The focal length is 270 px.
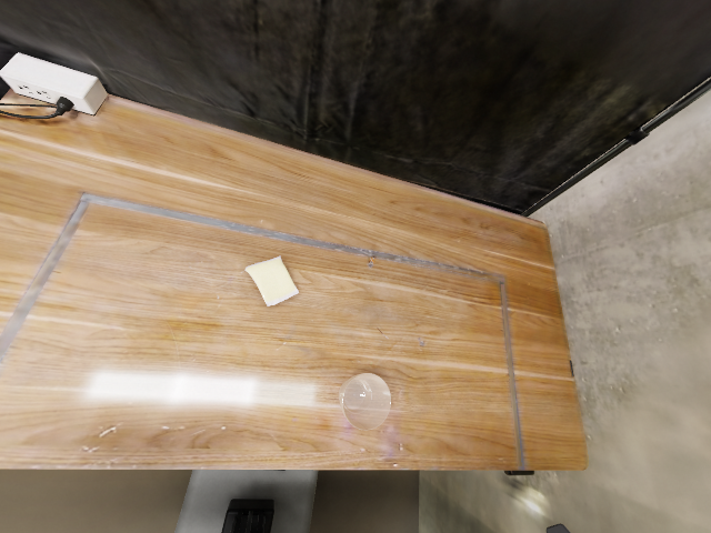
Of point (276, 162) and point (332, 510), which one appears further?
point (332, 510)

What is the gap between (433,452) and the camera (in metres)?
0.58

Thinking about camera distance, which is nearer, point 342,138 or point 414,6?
point 414,6

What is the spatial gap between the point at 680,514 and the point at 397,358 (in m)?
0.64

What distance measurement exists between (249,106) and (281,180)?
0.17 m

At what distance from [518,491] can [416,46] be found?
1.26 meters

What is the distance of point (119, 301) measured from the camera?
52.0cm

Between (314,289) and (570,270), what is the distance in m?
0.80

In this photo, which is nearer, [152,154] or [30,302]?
[30,302]

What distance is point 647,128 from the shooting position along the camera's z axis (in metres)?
0.60

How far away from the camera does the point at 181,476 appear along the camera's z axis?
1.12m

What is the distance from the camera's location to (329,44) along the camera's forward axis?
478 mm

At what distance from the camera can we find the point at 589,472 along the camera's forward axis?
0.67 metres

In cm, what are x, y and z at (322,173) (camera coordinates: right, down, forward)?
(-8.6, -25.6, 73.7)

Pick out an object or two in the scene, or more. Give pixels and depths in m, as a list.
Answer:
- clear cup (366, 414): 0.522 m
- yellow sponge (271, 292): 0.579 m
- white power box (42, 77): 0.570 m

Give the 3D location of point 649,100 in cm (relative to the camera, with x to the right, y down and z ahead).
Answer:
(64.2, -36.1, 55.7)

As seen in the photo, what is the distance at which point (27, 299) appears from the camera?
1.593 feet

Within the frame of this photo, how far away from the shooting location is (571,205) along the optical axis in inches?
33.74
